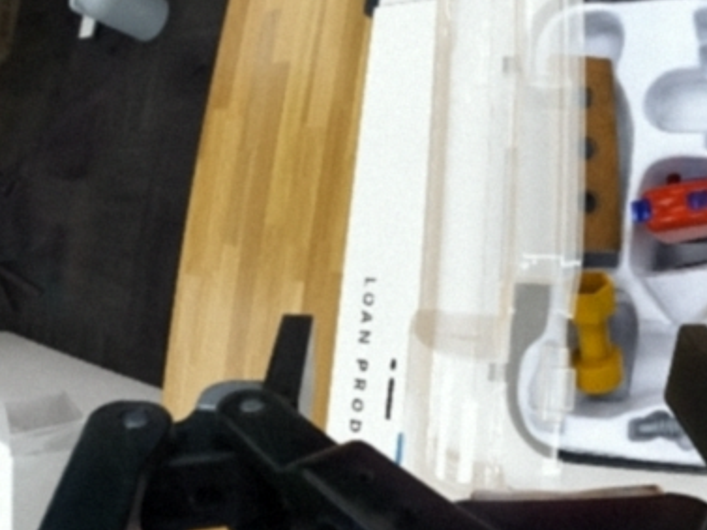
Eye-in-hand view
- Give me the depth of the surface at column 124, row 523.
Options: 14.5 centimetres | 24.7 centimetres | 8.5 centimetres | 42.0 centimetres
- 8.5 centimetres
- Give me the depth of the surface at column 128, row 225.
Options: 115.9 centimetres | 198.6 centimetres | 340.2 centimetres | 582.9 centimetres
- 198.6 centimetres
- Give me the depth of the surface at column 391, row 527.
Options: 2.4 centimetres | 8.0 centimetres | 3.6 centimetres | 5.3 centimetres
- 8.0 centimetres
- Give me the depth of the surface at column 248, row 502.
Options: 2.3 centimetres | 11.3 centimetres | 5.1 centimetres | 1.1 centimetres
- 11.3 centimetres
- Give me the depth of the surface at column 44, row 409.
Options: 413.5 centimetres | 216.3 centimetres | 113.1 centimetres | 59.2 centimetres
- 113.1 centimetres
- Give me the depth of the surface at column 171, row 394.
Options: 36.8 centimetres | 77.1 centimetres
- 77.1 centimetres
